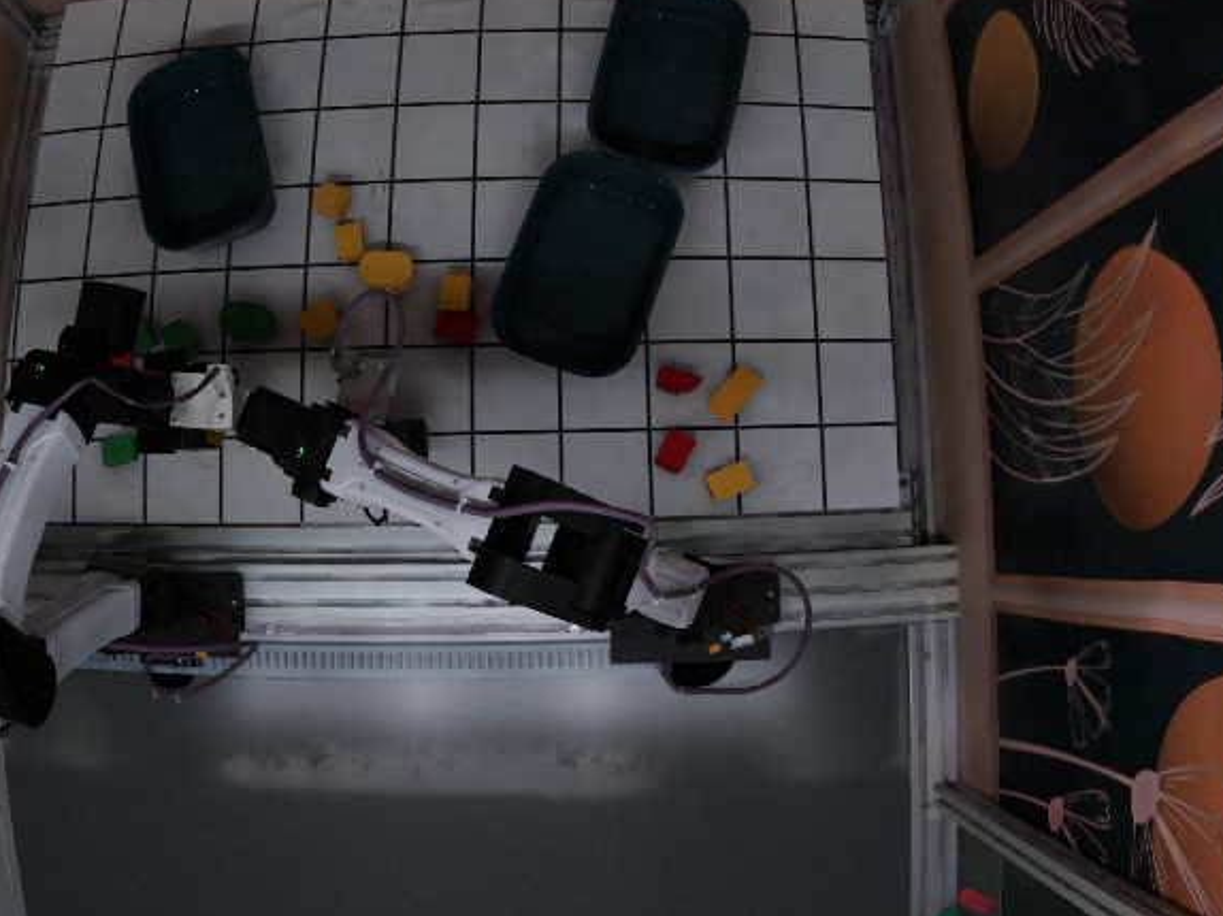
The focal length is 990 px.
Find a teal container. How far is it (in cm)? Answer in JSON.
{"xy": [648, 45], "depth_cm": 116.5}
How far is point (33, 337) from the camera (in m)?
1.02
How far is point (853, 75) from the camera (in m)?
1.21
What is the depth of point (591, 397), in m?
1.11
